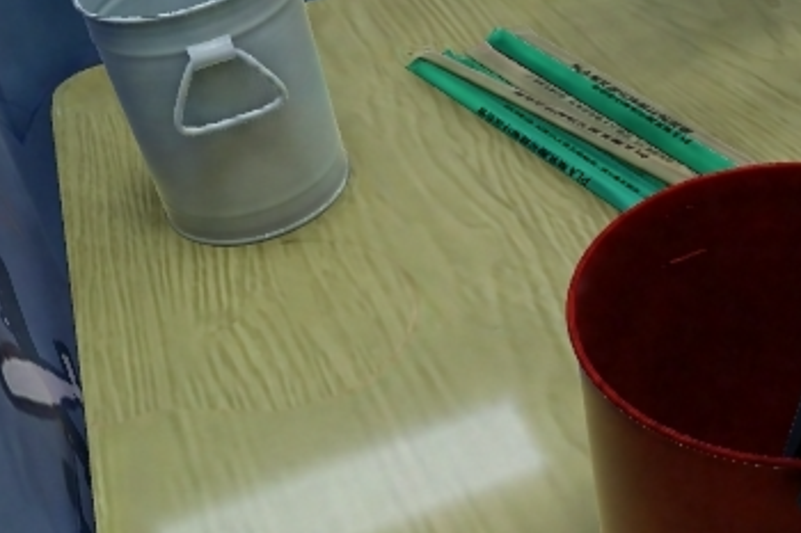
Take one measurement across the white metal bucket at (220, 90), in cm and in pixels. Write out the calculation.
Actual size: about 9.0 cm
Opposite edges: (125, 115), (318, 51)
Apparent size = sqrt((318 - 125)^2 + (115 - 51)^2) = 203 px
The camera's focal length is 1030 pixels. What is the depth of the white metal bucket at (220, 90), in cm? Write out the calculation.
Depth = focal length * actual size / apparent size = 1030 * 9.0 / 203 = 45.7 cm
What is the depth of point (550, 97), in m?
0.519
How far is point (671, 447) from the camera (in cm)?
20.5
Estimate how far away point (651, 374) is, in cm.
29.3
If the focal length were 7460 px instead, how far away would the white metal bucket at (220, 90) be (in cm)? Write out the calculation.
Depth = focal length * actual size / apparent size = 7460 * 9.0 / 203 = 330.7 cm
